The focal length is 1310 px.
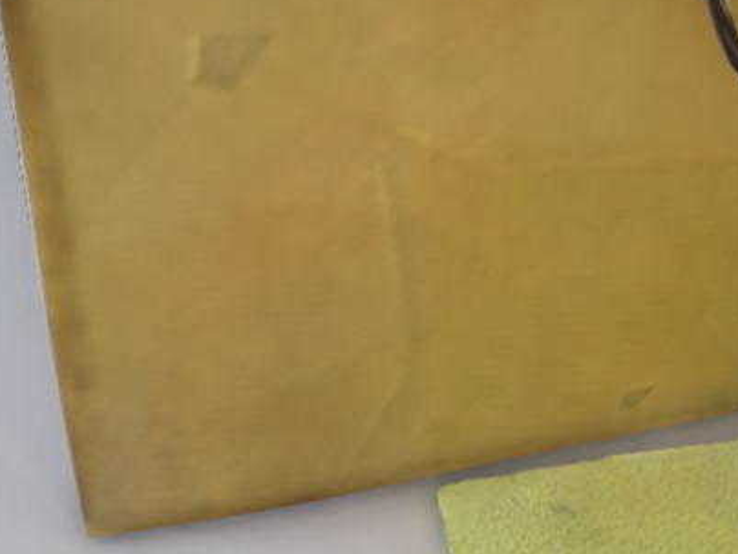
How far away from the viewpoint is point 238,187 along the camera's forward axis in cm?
39.7

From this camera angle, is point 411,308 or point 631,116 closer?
point 631,116

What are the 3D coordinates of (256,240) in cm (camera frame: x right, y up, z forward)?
(-3.5, 1.2, 41.4)

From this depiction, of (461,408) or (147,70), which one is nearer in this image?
(147,70)

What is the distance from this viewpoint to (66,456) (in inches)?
20.50

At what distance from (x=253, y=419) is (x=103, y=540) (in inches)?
3.08

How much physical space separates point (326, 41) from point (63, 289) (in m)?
0.12

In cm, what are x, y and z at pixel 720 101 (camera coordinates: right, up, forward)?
(11.5, 5.7, 42.4)

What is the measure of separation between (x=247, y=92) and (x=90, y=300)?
0.293 feet

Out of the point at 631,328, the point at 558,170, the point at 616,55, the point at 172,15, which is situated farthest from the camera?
the point at 631,328

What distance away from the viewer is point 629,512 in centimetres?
50.4

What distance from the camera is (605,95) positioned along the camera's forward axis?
1.344ft

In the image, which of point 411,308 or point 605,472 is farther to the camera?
point 605,472

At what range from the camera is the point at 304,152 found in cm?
39.5

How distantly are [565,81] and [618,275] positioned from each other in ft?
0.31

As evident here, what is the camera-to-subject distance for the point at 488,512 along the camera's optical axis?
50.2 centimetres

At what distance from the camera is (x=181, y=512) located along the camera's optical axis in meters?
0.49

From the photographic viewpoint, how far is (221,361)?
44.5cm

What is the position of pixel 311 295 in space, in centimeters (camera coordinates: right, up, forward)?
(-1.9, -0.6, 43.5)

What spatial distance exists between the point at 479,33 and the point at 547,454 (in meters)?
0.21

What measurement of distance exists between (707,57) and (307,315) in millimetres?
155

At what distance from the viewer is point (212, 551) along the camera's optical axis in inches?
19.30

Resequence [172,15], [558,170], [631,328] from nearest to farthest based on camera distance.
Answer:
[172,15] < [558,170] < [631,328]
